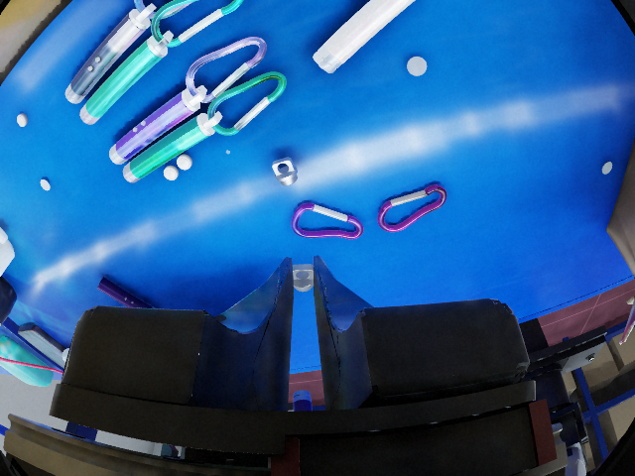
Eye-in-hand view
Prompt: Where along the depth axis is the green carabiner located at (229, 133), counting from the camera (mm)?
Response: 158 mm

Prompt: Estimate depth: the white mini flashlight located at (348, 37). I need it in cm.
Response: 12.0 cm

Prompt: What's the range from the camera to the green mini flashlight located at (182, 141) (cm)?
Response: 15.3 cm

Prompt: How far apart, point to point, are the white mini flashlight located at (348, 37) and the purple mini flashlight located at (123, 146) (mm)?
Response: 130 mm

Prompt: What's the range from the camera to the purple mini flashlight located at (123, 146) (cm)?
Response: 15.4 cm

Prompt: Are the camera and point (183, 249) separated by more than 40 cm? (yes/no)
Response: no

